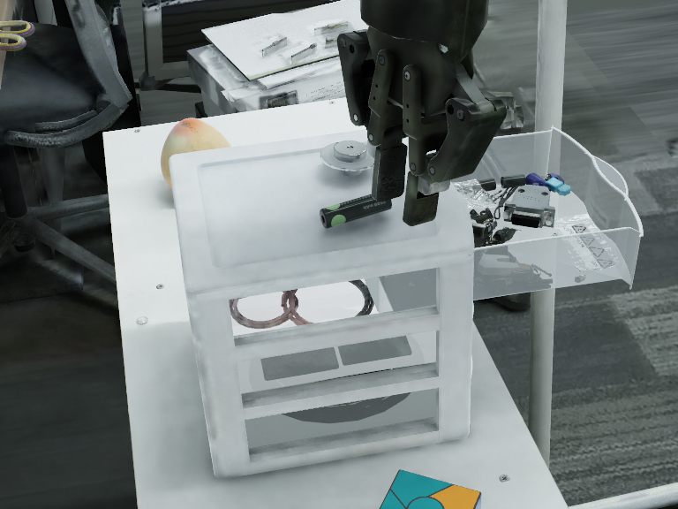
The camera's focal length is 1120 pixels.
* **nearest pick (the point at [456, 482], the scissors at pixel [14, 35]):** the point at [456, 482]
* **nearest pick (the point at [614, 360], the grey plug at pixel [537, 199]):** the grey plug at pixel [537, 199]
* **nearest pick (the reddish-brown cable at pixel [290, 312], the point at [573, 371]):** the reddish-brown cable at pixel [290, 312]
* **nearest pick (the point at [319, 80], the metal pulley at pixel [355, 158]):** the metal pulley at pixel [355, 158]
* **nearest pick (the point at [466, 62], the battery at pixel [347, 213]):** the point at [466, 62]
